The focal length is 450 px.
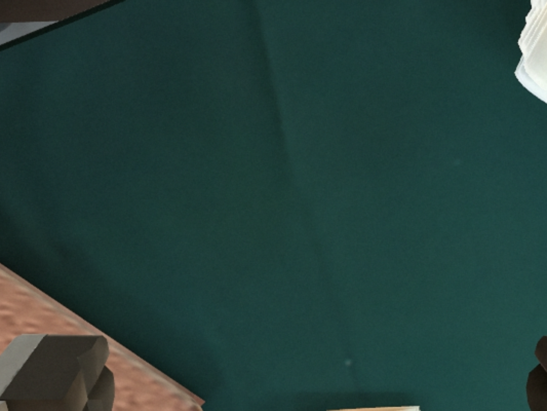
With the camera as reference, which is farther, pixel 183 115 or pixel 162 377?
pixel 162 377

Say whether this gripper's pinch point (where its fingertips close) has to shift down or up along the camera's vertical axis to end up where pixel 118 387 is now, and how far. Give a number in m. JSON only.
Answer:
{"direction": "down", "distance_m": 0.092}

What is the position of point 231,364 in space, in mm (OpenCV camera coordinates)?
(-33, 124, 354)

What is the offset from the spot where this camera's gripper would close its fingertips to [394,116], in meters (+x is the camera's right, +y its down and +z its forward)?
(0.066, -0.084, 0.193)

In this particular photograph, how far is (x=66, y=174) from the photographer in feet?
0.957

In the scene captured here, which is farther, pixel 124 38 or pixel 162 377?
pixel 162 377

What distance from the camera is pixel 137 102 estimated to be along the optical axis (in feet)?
0.900

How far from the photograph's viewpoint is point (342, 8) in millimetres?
255

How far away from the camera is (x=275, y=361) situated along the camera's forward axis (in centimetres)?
35.3

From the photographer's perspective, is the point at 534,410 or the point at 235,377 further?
the point at 235,377

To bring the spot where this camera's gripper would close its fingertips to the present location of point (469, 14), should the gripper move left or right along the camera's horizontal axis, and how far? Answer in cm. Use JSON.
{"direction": "right", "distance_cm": 10.2}

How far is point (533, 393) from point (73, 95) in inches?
10.73

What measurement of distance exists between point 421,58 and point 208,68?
0.125 metres

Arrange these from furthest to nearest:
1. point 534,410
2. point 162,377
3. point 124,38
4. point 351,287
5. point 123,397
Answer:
point 162,377
point 351,287
point 123,397
point 124,38
point 534,410

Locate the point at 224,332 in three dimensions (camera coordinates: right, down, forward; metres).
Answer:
(-0.037, 0.096, 0.342)

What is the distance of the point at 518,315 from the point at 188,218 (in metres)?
0.254

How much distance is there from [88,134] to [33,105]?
36 mm

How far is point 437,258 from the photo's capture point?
0.318 meters

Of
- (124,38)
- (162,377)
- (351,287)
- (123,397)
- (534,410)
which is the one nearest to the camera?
(534,410)

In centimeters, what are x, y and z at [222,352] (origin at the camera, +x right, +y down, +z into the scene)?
(-4.0, 11.4, 35.0)

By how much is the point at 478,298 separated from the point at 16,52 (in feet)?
1.134

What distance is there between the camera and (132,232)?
30.9cm

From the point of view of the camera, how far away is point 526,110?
0.278 meters

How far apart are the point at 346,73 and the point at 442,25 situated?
0.196 feet

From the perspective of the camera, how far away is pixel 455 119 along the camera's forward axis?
0.919ft

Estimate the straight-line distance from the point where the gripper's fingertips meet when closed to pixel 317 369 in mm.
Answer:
290

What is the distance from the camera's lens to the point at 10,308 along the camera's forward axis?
0.926ft
